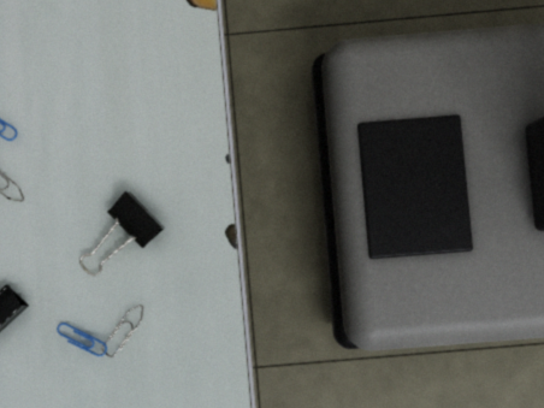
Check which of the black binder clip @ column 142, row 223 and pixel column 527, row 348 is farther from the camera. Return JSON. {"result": "pixel column 527, row 348"}
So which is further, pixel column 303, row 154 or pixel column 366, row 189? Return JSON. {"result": "pixel column 303, row 154"}
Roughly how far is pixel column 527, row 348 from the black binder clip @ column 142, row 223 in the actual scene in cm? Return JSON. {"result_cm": 94.3}
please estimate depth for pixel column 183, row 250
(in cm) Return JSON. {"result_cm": 29.1}
